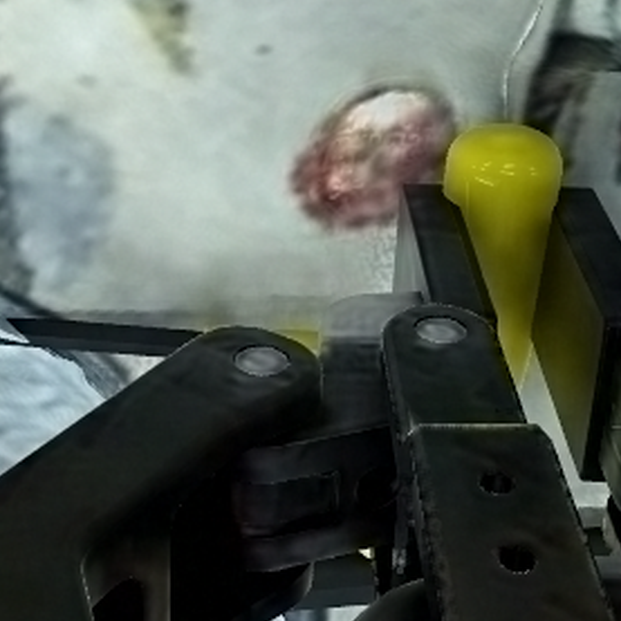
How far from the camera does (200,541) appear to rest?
13.4 cm

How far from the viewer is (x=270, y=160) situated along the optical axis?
0.547 ft

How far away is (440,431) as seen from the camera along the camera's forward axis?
10.6cm

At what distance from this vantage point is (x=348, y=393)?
128 mm

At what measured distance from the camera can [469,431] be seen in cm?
10.6

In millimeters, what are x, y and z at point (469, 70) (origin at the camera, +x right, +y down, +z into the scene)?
(20, -31, 160)

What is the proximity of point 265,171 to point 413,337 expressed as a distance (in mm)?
50

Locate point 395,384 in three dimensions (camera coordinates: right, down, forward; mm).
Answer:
(8, 7, 119)

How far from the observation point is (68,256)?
16.9cm

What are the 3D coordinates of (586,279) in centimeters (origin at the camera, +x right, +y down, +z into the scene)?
(3.1, -0.4, 14.5)

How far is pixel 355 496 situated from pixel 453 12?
0.192ft

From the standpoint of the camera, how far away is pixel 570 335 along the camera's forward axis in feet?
0.499

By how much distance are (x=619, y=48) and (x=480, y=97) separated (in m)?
0.022

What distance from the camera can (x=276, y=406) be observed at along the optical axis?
4.60 inches

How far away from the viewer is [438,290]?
0.140m
